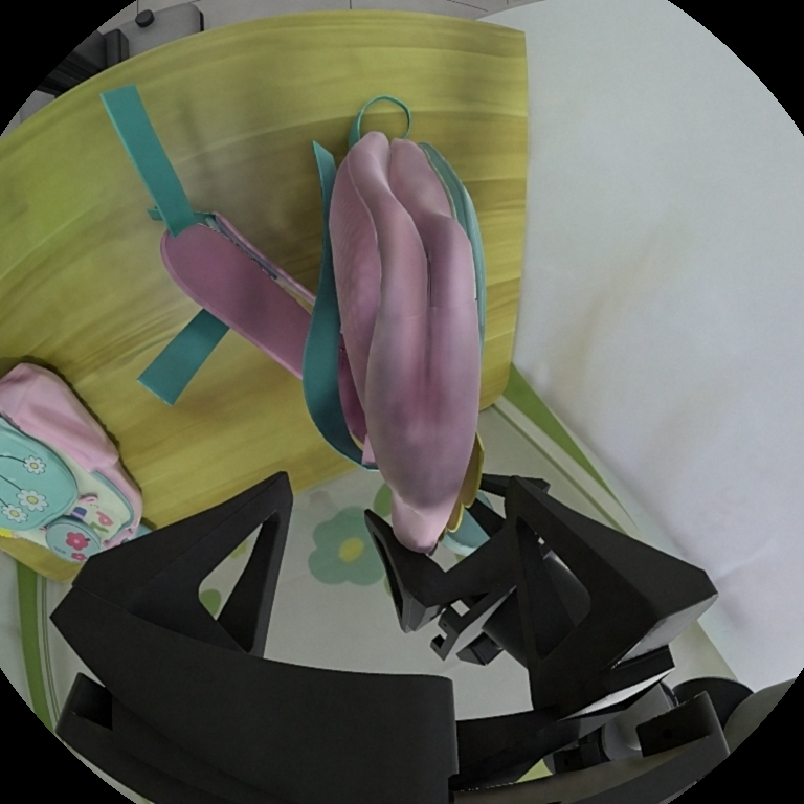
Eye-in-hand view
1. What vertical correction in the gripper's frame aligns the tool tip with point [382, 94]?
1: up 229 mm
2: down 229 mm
1
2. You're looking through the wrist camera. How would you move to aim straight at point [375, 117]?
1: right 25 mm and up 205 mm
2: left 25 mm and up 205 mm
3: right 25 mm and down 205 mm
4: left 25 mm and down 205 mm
2
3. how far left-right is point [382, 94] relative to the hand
left 19 mm
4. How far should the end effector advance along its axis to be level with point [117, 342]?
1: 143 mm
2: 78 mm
1
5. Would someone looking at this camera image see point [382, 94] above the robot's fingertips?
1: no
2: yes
2
